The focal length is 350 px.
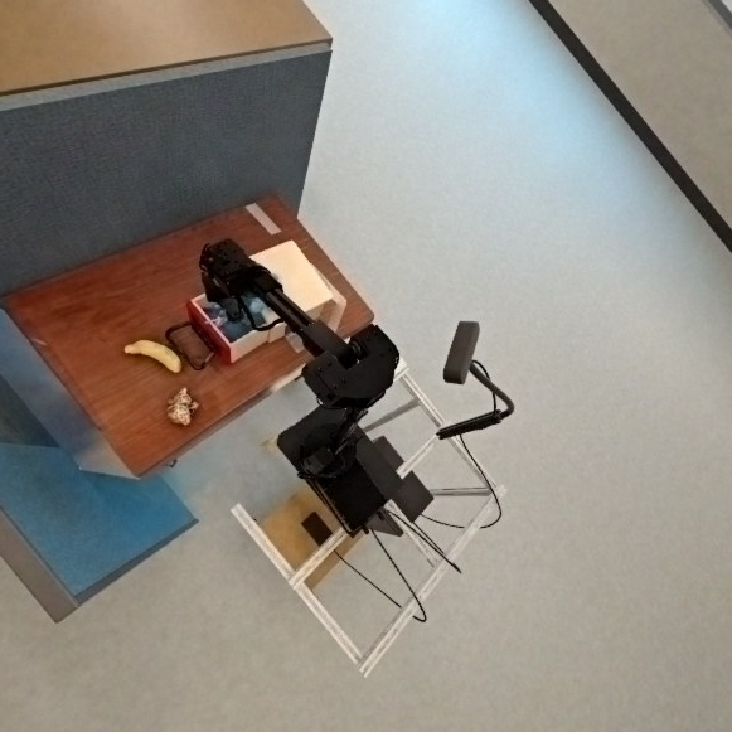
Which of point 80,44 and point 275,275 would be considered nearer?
point 275,275

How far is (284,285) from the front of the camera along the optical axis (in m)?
0.728

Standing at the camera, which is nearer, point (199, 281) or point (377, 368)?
point (377, 368)

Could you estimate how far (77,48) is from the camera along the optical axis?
868mm

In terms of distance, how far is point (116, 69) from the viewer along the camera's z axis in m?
0.883

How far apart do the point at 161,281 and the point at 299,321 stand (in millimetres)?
488

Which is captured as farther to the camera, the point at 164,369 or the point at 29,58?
the point at 29,58

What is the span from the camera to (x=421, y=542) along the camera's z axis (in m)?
0.760

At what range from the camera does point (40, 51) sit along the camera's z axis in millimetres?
836

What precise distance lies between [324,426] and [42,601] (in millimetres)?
453

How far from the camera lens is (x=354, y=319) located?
87.5cm

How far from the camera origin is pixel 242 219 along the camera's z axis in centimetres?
86.8

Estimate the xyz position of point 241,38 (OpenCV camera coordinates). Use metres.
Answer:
(-0.344, -0.893, 1.053)

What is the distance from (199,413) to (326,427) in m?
0.252

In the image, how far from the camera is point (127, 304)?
2.352 ft

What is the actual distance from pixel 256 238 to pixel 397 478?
0.643 meters

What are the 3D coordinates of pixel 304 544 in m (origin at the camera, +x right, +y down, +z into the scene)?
(-0.209, 0.611, 1.152)
